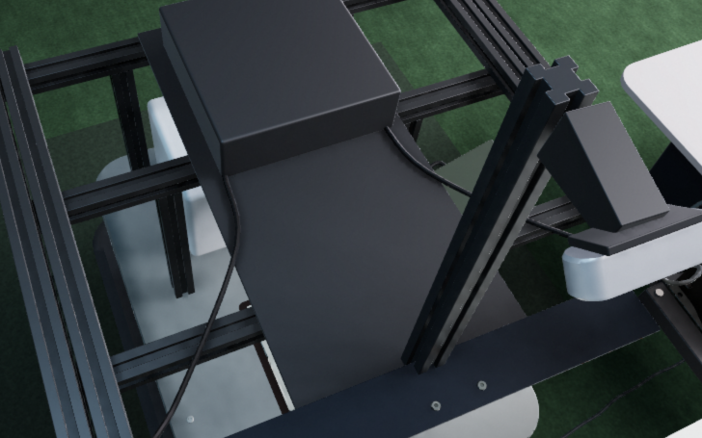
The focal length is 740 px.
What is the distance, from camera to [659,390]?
165.2 centimetres

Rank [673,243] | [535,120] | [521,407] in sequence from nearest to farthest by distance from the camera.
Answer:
[673,243] → [535,120] → [521,407]

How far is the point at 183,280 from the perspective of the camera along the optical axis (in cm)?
109.5

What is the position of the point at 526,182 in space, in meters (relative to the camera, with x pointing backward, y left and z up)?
(-0.493, -0.114, 0.024)

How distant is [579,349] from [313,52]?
0.46 m

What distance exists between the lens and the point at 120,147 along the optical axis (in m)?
1.84

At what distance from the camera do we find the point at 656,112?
1.43 m

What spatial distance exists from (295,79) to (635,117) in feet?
4.82

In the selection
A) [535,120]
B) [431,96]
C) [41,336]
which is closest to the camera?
[535,120]

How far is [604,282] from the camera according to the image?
0.38 m

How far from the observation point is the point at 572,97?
425 millimetres

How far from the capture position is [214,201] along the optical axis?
859mm

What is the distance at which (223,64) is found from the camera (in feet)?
2.90

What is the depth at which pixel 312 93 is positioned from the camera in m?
0.87

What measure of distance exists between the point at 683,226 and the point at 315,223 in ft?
1.67

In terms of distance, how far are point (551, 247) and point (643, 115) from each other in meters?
0.55

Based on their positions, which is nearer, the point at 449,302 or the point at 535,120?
the point at 535,120

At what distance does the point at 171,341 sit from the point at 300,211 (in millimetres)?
211

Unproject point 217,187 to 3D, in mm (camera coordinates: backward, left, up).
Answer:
(-871, 158, 38)

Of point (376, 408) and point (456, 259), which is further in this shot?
point (376, 408)

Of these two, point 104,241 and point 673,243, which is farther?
point 104,241

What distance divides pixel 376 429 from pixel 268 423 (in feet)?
0.33

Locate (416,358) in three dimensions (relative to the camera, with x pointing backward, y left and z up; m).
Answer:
(-0.753, -0.064, -0.139)
